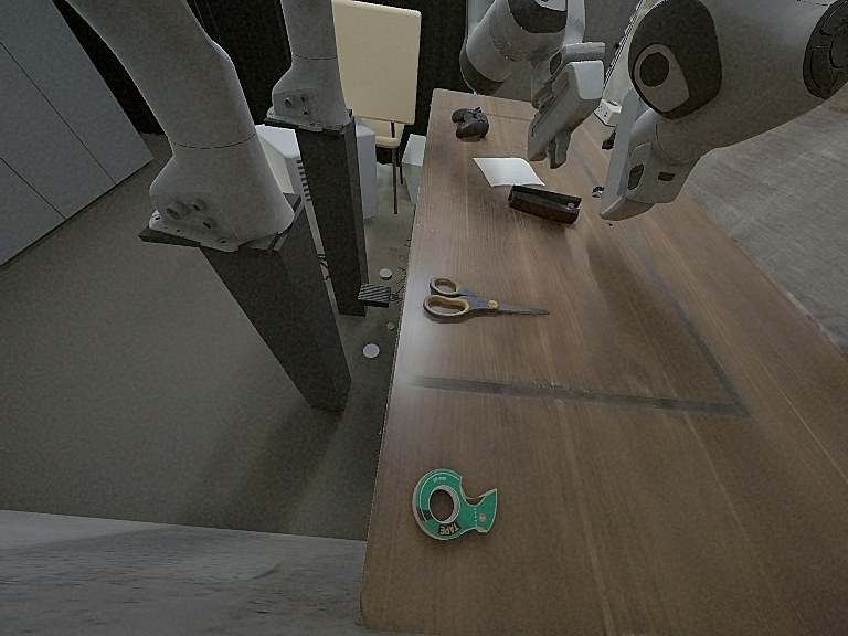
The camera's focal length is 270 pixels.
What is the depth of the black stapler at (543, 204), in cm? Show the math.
Physical size ≈ 15.4 cm
Edges: (508, 197), (579, 211)
Apparent size = sqrt((579 - 508)^2 + (211 - 197)^2) = 72 px
Depth = focal length * physical size / apparent size = 270 * 15.4 / 72 = 57.8 cm
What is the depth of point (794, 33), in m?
0.228
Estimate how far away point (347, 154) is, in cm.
81.4
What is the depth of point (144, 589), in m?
0.268
